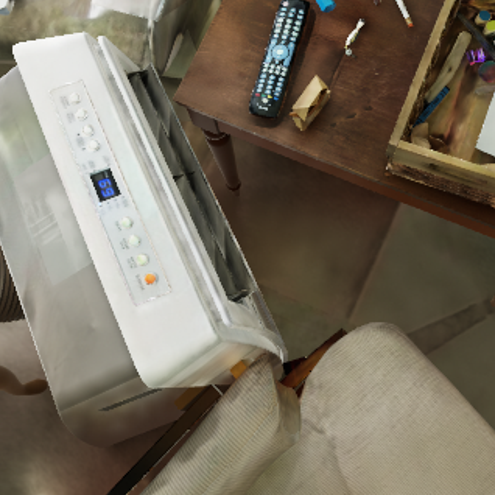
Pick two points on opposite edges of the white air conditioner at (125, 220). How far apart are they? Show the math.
True size ≈ 28.6 cm
Edge pixels: (8, 267), (210, 186)
Size in pixels = √((210 - 8)² + (267 - 186)²) = 218 px
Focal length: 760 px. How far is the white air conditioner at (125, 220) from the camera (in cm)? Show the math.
Distance = focal length × true size / size in pixels = 760 × 28.6 / 218 = 99.7 cm
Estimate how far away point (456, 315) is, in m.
1.607
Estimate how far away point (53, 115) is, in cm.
99.0
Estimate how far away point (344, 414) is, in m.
1.155
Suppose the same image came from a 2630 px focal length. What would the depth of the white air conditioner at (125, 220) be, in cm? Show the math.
Distance = focal length × true size / size in pixels = 2630 × 28.6 / 218 = 345.0 cm
